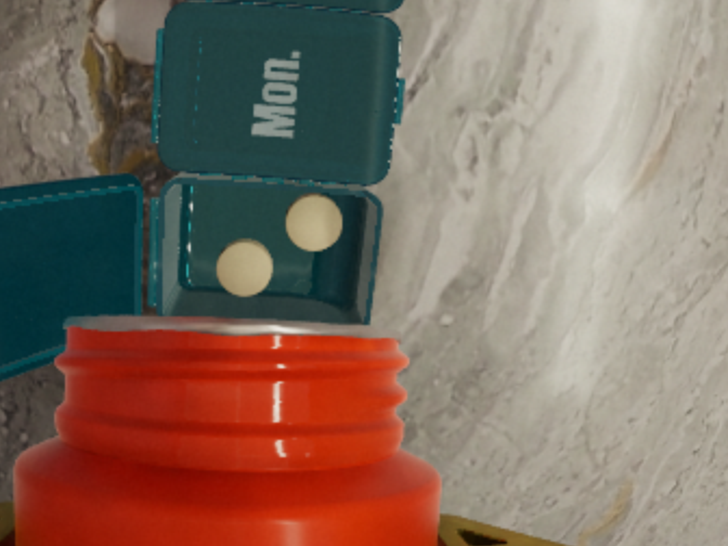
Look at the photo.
shift to point the jaws at the cream pill at (241, 280) - 0.2 centimetres to the right, then 2.3 centimetres up
approach-axis distance from the jaw tips to the cream pill at (241, 280) - 4.6 centimetres
